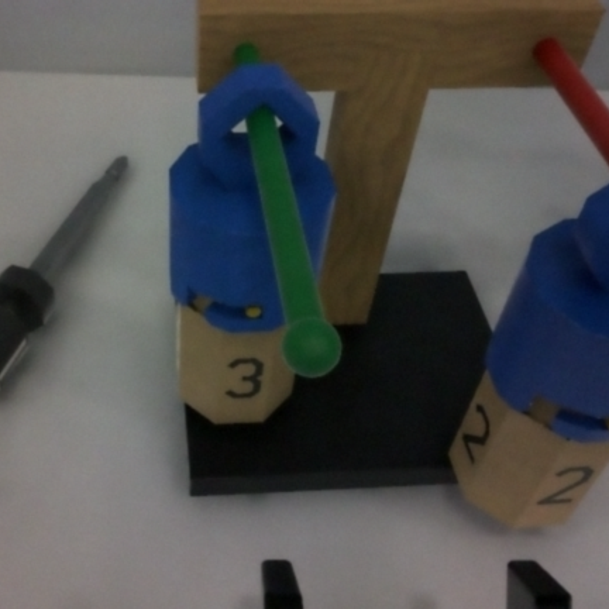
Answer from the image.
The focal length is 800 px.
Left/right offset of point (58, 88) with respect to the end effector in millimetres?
135 to the left

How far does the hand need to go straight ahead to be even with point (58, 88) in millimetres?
299

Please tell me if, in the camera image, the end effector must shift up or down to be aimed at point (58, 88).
up

